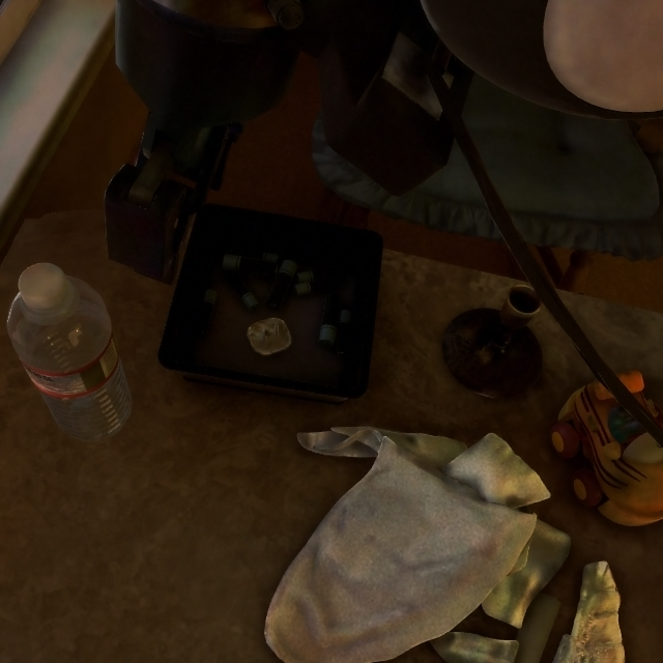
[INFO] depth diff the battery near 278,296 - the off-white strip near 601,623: 108 millimetres
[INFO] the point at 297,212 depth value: 1472 millimetres
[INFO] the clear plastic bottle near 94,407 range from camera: 540 millimetres
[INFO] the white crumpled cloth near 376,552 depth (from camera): 537 millimetres
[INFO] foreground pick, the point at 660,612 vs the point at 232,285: The point at 660,612
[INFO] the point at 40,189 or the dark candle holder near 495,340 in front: The dark candle holder near 495,340
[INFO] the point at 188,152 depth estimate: 306 millimetres
